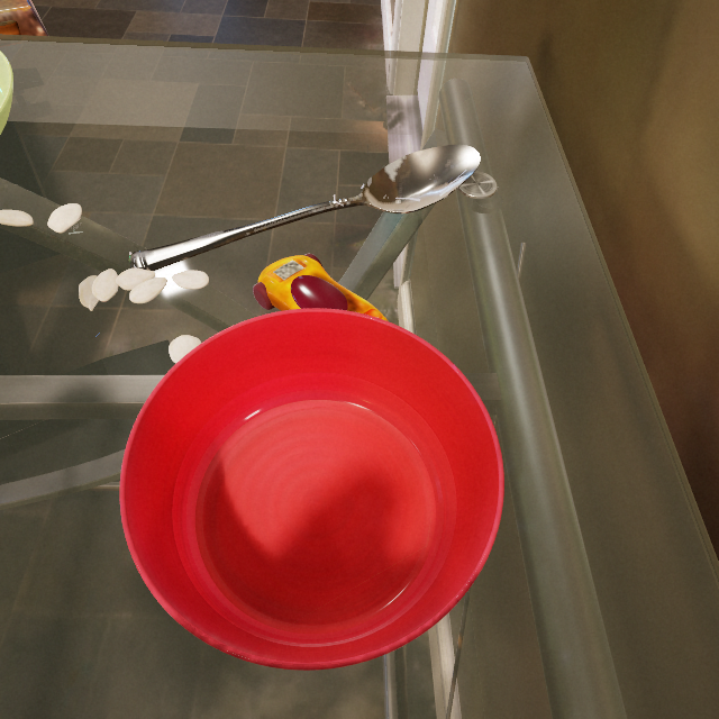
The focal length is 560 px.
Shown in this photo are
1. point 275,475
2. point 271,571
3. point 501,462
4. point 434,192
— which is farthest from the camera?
point 434,192

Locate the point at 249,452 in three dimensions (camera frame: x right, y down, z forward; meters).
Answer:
(-0.044, 0.038, 0.225)

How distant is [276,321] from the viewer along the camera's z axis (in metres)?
0.210

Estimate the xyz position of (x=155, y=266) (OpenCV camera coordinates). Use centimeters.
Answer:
(-10.3, -4.7, 28.1)

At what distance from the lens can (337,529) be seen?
0.209 meters

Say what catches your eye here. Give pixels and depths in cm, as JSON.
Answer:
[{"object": "metal spoon", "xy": [424, 187], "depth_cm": 32.5}, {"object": "red bowl", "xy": [314, 418], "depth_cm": 23.5}, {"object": "spilt seed", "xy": [135, 276], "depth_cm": 27.5}]

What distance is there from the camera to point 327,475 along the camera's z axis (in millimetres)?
221

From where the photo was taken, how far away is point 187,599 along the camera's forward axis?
6.50 inches

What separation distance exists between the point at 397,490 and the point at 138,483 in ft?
0.314

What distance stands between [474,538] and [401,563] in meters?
0.039

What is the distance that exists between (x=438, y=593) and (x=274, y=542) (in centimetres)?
6.6

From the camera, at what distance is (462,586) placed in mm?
156

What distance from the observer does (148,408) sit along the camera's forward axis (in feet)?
0.604

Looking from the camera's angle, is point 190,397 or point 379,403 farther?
point 379,403

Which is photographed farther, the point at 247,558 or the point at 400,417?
the point at 400,417

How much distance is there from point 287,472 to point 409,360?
0.216 feet

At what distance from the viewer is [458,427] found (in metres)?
0.203

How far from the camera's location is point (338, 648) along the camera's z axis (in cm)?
16.4
